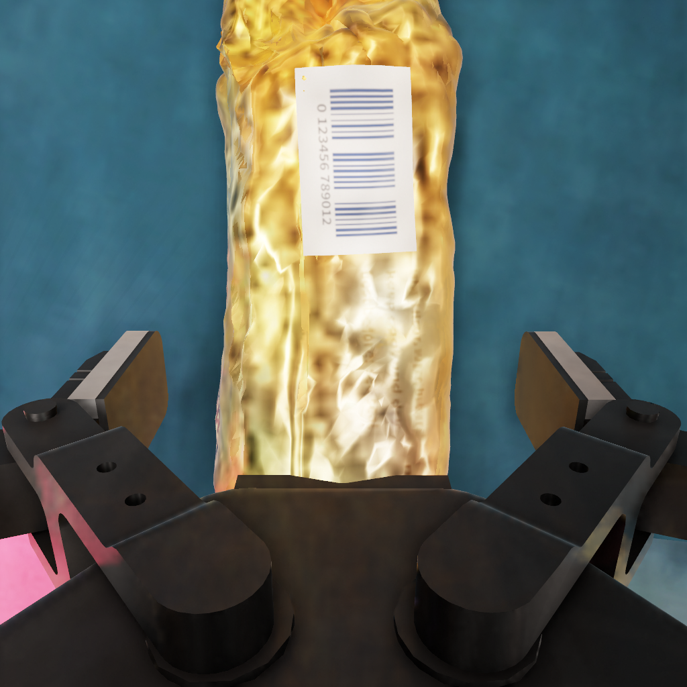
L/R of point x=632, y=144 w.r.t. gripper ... right
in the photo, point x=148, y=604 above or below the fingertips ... below
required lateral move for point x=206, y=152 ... left
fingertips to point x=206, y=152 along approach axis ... 44 mm
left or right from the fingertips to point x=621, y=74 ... right
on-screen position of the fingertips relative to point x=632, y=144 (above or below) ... below
